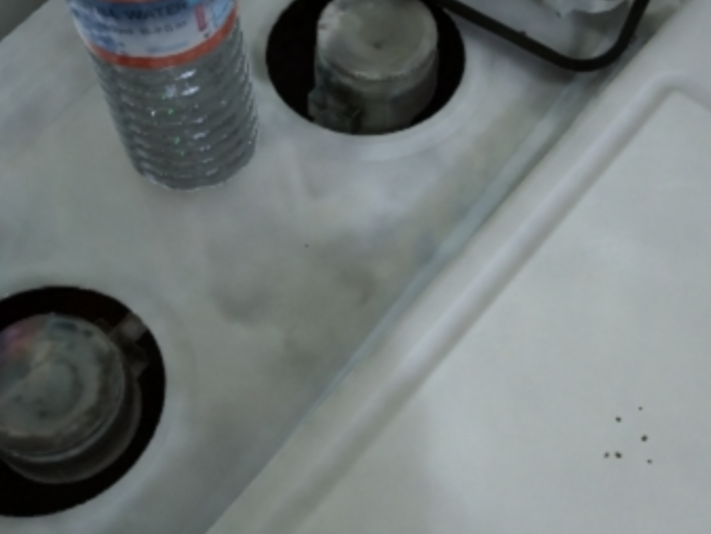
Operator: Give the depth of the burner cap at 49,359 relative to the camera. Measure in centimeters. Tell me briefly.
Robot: The distance between the lens and the burner cap at 49,359 is 40.0 cm.
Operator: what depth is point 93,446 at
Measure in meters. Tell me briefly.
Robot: Point 93,446 appears at a camera distance of 0.397 m.
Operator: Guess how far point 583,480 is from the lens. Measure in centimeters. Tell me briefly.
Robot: The depth of point 583,480 is 32.3 cm.
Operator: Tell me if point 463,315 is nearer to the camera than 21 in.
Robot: Yes
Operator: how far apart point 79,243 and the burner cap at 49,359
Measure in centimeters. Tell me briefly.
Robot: Point 79,243 and the burner cap at 49,359 are 6.5 cm apart.
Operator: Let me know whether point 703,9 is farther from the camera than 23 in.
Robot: No
